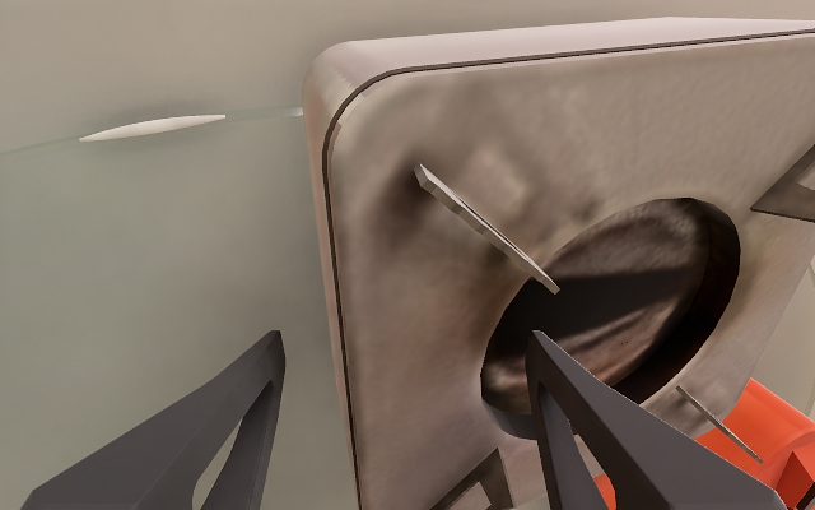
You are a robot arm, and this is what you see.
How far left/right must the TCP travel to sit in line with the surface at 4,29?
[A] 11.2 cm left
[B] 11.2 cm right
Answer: [A] 11.2 cm left
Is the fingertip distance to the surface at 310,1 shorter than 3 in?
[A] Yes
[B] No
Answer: [B] No
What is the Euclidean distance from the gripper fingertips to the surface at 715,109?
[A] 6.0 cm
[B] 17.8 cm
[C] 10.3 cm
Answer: [C] 10.3 cm
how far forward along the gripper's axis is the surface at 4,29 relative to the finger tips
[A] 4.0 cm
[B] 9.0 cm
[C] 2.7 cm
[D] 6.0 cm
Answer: [A] 4.0 cm
